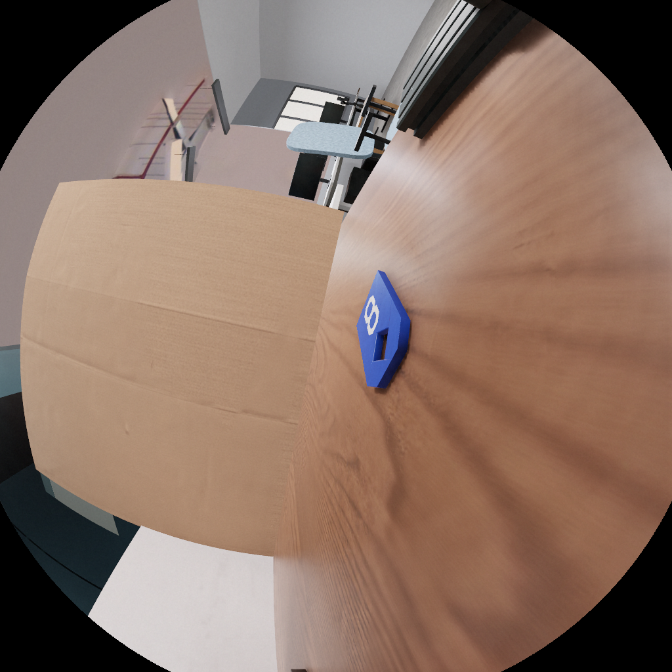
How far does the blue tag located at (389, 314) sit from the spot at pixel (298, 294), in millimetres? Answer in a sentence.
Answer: My estimate is 351 mm.
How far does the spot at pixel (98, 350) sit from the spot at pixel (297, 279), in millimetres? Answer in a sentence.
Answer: My estimate is 453 mm.
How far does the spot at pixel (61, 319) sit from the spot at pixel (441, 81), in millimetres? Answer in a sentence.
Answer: My estimate is 731 mm.
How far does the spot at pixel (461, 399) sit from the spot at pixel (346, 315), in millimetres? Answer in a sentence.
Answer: My estimate is 191 mm.
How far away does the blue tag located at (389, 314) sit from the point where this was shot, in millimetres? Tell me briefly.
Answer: Somewhere near 126 mm.
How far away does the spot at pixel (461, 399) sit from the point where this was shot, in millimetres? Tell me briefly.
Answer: 69 mm from the camera.
